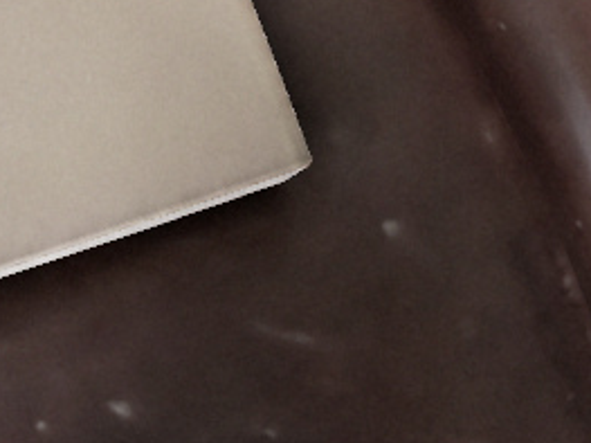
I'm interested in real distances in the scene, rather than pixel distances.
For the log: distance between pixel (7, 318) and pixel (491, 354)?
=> 7.3 cm
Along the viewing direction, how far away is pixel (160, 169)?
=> 7.3 cm
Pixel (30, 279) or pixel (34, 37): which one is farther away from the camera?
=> pixel (30, 279)
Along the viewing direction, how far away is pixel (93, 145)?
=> 7.2 cm
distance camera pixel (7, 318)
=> 9.0 cm
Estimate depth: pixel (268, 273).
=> 9.7 cm
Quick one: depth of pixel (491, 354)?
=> 10.2 cm
